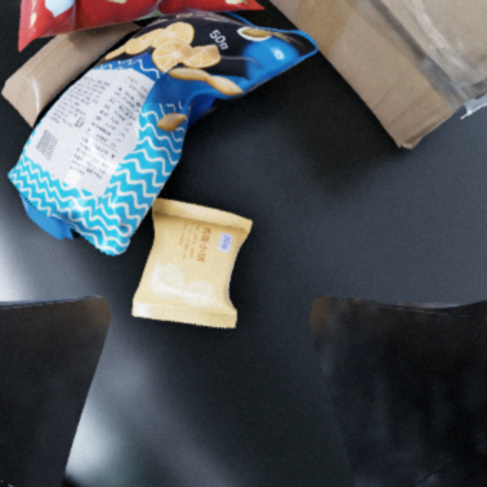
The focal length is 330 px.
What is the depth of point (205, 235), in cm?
19.9
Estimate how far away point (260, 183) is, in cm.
23.1
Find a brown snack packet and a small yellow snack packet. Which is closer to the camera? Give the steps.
Brown snack packet: pixel (30, 98), depth ≈ 21.8 cm
Small yellow snack packet: pixel (173, 281), depth ≈ 19.4 cm
Depths: 19.4 < 21.8
Closer: small yellow snack packet
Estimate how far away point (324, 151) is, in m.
0.235
